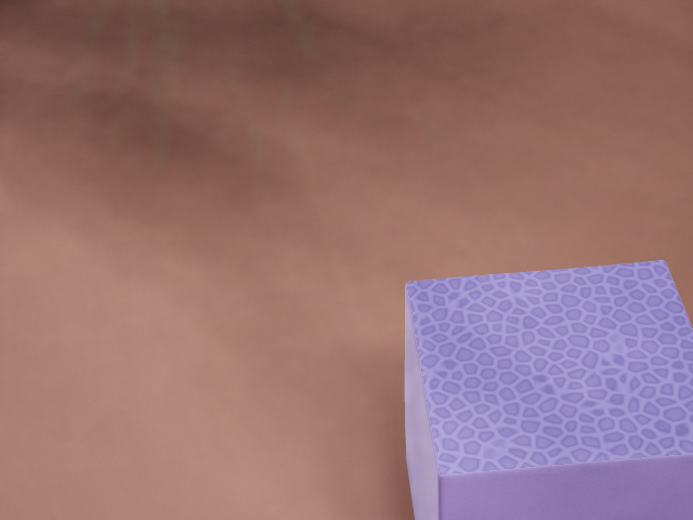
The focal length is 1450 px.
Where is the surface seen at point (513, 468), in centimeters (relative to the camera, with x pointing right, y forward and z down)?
(3.3, 28.2, 4.1)

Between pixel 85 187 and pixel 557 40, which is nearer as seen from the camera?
pixel 85 187

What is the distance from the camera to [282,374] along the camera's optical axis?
0.393 meters

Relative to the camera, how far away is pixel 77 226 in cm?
44.8

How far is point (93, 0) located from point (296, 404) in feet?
0.787

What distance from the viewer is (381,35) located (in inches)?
20.89

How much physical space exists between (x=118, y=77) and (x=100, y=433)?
0.177m

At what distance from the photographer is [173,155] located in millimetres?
476

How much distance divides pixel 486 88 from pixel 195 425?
181mm

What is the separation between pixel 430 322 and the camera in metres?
0.316

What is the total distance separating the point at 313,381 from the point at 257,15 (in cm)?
20.1

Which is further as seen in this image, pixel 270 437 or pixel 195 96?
pixel 195 96

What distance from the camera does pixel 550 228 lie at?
0.438 metres

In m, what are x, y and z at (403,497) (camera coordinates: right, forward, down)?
(0.014, 0.357, 0.059)

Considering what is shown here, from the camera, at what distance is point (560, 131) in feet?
1.566

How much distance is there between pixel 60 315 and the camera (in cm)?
41.6

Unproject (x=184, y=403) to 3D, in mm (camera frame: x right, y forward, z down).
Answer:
(-43, 386, 38)

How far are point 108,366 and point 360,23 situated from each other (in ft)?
0.641

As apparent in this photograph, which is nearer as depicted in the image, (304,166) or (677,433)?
(677,433)

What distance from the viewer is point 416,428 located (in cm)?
32.7

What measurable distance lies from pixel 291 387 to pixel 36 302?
0.085 meters

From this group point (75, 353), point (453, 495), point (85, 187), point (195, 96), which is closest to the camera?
point (453, 495)

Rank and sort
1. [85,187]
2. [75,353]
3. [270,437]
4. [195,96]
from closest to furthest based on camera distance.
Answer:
[270,437] < [75,353] < [85,187] < [195,96]
